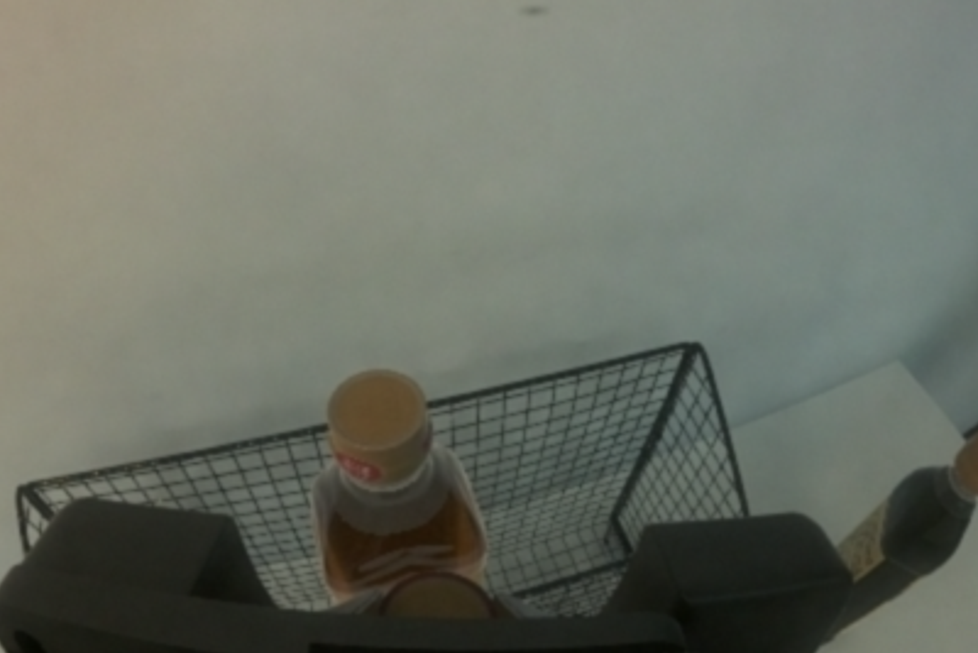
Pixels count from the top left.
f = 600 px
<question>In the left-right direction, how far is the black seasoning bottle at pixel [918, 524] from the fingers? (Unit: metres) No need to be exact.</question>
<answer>0.28 metres to the right</answer>
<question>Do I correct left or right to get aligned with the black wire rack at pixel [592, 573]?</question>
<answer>Right</answer>
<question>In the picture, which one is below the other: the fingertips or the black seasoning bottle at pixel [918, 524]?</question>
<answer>The fingertips</answer>
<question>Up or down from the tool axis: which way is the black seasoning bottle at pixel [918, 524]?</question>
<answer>Down</answer>
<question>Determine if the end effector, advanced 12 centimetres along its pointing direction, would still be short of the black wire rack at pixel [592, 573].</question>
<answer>No</answer>
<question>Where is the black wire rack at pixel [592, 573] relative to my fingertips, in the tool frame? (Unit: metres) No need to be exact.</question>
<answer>0.07 metres to the right; 0.07 metres down; 0.08 metres forward</answer>
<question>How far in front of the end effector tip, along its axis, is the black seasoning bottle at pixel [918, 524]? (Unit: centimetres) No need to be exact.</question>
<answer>9 centimetres</answer>
